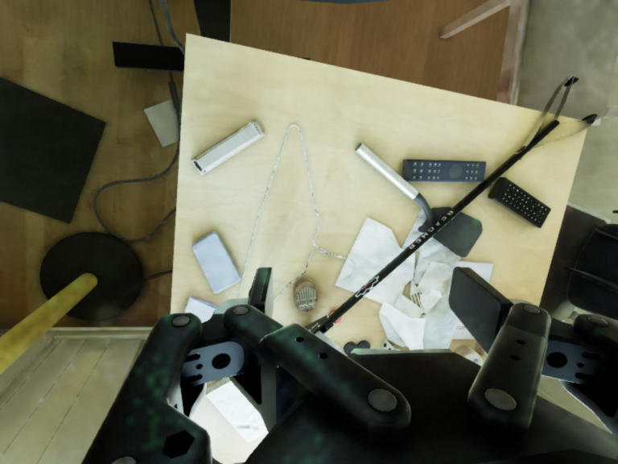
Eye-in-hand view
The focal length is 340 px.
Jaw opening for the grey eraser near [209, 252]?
Roughly 2.2 inches

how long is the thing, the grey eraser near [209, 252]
Roughly 4.3 inches

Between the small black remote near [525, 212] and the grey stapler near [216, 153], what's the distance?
Roughly 27.3 inches

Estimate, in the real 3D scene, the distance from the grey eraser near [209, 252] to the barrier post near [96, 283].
Roughly 34.8 inches

